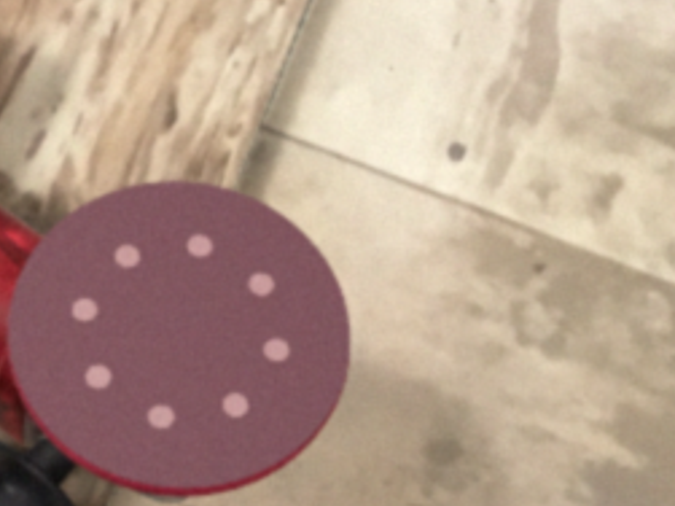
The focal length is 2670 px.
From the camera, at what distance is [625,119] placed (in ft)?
3.603

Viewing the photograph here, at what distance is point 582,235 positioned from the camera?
3.511 ft

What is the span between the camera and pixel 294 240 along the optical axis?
2.954ft

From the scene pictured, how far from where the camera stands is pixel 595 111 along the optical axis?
1.098m

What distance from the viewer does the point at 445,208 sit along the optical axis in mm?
1066
